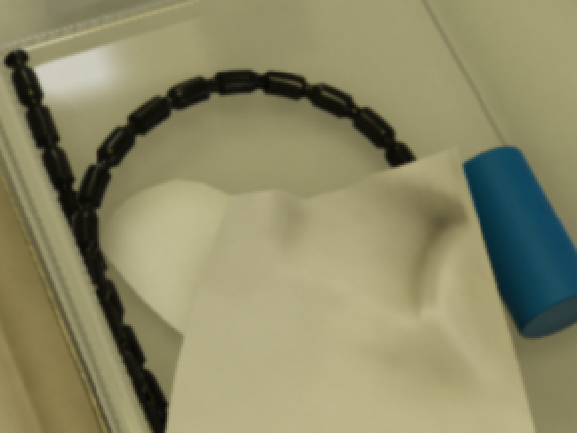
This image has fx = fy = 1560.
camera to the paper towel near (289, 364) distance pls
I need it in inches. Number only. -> 19.7
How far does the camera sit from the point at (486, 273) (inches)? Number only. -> 19.4
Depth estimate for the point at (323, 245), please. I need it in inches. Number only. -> 20.5
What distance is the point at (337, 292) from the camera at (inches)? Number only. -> 20.2
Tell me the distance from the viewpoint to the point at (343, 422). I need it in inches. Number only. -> 19.2
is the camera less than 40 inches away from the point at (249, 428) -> yes
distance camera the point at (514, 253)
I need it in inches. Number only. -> 20.2
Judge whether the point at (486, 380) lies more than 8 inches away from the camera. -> yes
